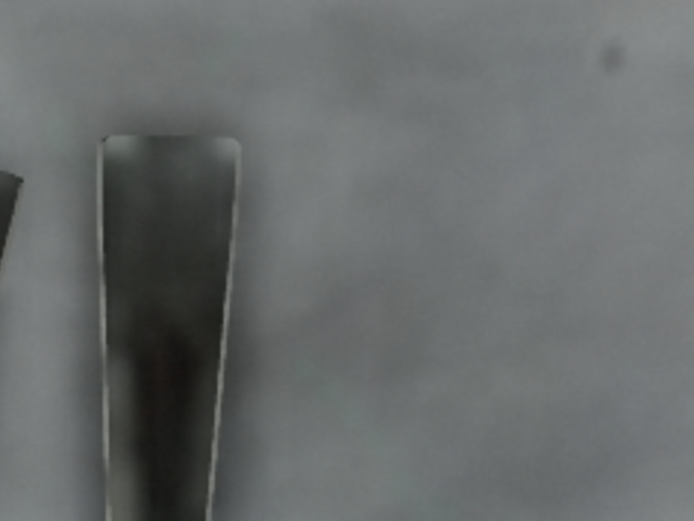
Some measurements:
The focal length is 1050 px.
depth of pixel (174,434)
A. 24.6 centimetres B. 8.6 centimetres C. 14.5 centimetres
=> C. 14.5 centimetres
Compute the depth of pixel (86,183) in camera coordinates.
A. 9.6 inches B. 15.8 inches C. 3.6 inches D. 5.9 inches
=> D. 5.9 inches
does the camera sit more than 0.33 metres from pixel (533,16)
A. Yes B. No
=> B. No
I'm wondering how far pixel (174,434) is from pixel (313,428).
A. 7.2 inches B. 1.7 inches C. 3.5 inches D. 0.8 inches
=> D. 0.8 inches
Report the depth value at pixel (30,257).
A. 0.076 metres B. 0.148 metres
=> B. 0.148 metres
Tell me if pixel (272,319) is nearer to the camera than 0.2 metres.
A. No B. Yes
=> B. Yes
